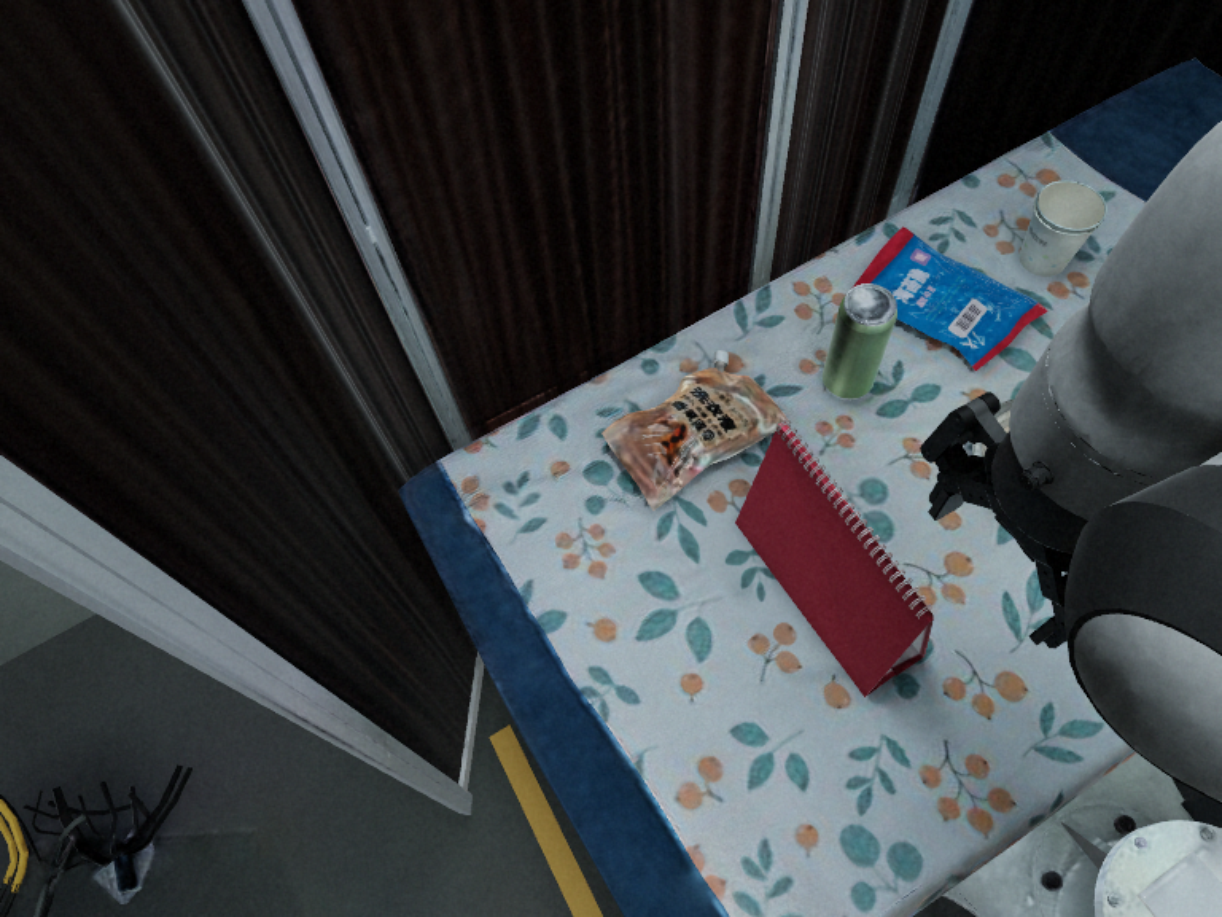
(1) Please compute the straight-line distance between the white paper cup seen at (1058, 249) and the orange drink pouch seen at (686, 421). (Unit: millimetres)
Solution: approx. 458 millimetres
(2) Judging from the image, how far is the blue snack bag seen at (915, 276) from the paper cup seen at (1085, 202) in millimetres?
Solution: approx. 198 millimetres
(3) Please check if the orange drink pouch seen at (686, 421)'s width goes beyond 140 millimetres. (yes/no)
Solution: no
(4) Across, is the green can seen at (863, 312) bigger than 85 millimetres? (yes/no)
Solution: no
